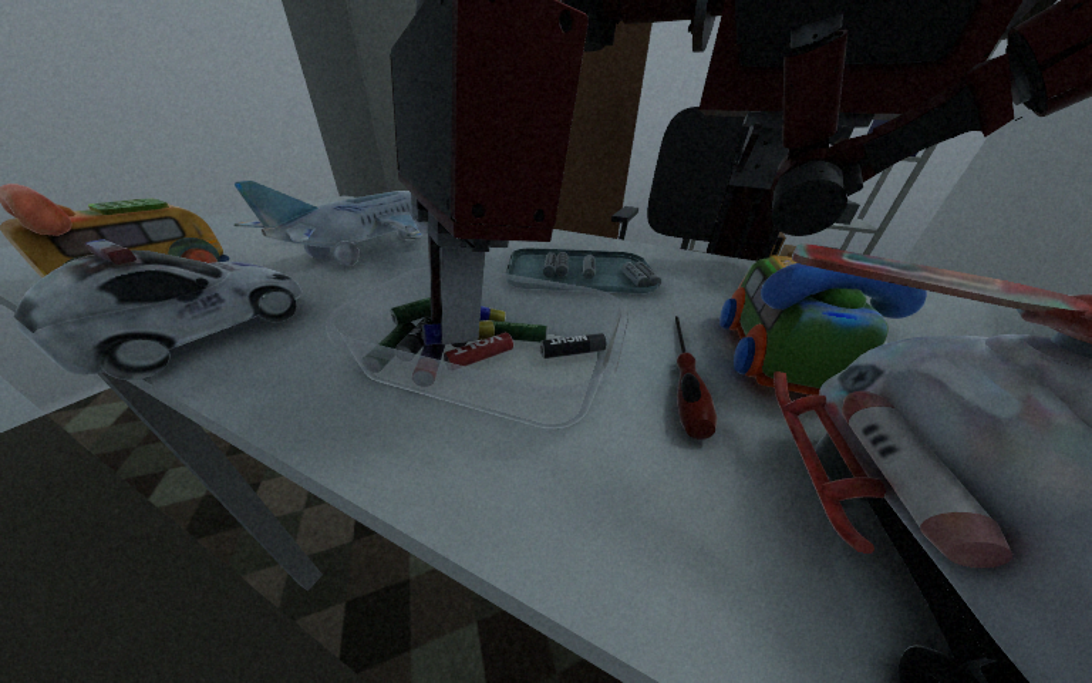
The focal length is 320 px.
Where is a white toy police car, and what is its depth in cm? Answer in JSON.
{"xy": [111, 332], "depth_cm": 18.9}
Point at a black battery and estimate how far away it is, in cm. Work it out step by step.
Position in the image: (599, 345)
Endpoints: (540, 349), (606, 341)
Size in the image = √((606 − 540)² + (349 − 341)²) = 66 px
Physical size ≈ 5.1 cm
Depth = focal length × physical size ÷ size in the image = 320 × 5.1 ÷ 66 = 24.7 cm
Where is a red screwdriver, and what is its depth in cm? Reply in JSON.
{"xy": [694, 399], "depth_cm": 18.3}
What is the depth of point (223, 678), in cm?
68.3
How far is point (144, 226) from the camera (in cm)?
29.8
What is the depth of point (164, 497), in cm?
99.7
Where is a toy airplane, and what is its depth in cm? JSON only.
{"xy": [363, 212], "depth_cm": 38.1}
